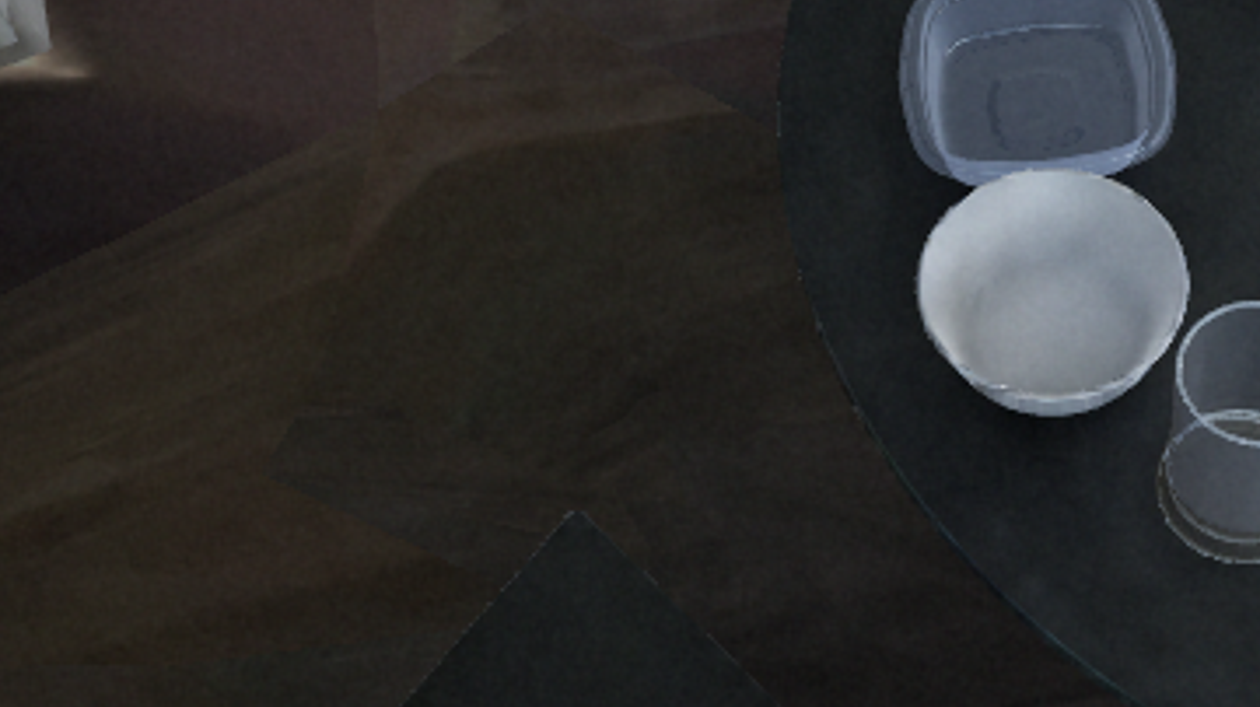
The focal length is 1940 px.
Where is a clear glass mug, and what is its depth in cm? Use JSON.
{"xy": [1247, 481], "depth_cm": 104.6}
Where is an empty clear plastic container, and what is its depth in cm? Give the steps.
Position in the image: (1048, 29)
Endpoints: (900, 82), (1175, 59)
Span in the image = √((1175 - 900)² + (82 - 59)²) = 276 px
Physical span ≈ 17.8 cm
Depth = focal length × physical span / span in the image = 1940 × 17.8 / 276 = 125.1 cm
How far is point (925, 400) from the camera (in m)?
1.225
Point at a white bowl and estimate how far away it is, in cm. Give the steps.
Position in the image: (1048, 246)
Endpoints: (963, 196), (1140, 374)
Span in the image = √((1140 - 963)² + (374 - 196)²) = 251 px
Physical span ≈ 15.9 cm
Depth = focal length × physical span / span in the image = 1940 × 15.9 / 251 = 122.9 cm
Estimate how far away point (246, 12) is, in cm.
252.8
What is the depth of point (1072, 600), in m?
1.141
